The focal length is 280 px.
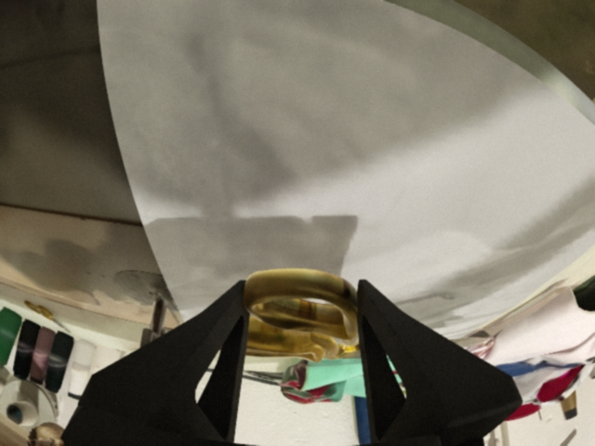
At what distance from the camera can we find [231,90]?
77 millimetres

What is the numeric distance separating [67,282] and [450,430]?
28.3 centimetres

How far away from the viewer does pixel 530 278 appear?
185mm

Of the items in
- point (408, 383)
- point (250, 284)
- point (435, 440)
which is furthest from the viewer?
point (250, 284)

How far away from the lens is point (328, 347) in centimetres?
15.7

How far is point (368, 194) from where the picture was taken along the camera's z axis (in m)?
0.111

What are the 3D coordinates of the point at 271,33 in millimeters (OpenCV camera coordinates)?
(-7, -50, 64)

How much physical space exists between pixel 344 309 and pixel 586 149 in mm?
142

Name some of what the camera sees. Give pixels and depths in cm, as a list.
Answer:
- white thread spool (79, 373): 34.6 cm
- scissors (281, 289): 9.8 cm

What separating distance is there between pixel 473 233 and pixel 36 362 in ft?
2.179

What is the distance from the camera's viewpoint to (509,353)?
0.904 feet

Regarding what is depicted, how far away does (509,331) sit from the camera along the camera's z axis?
26.2cm

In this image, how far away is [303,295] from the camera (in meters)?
0.098

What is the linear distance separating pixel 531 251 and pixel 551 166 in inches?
3.42

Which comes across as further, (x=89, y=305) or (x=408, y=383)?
(x=89, y=305)

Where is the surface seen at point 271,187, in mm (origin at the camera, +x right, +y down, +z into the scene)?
(-10, -14, 108)

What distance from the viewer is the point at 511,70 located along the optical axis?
0.065m

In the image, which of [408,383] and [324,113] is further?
[324,113]
